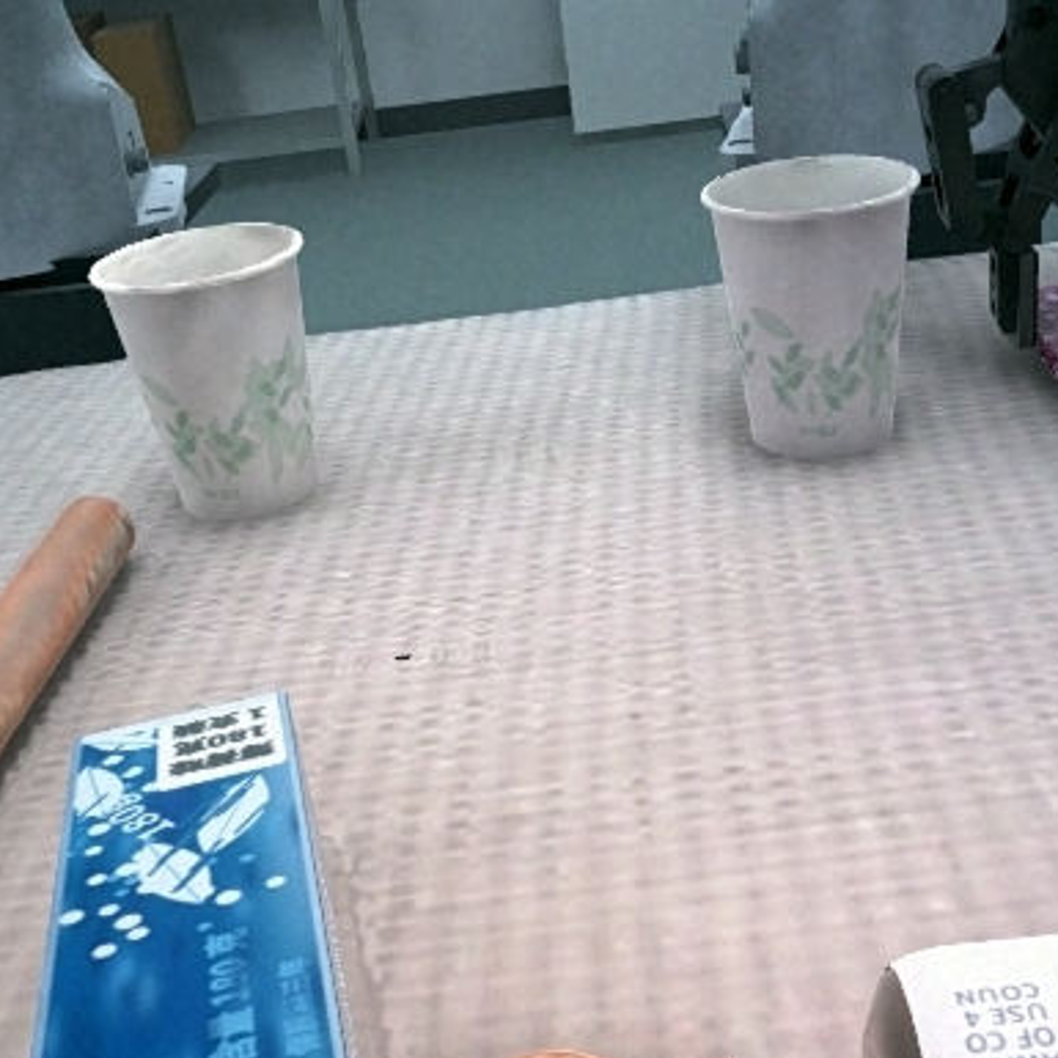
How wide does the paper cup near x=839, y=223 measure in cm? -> 5.8 cm
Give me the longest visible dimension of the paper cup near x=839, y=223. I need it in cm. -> 10.6 cm
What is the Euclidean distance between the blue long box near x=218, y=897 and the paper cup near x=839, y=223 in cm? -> 31.3 cm
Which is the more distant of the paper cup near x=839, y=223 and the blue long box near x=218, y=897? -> The paper cup
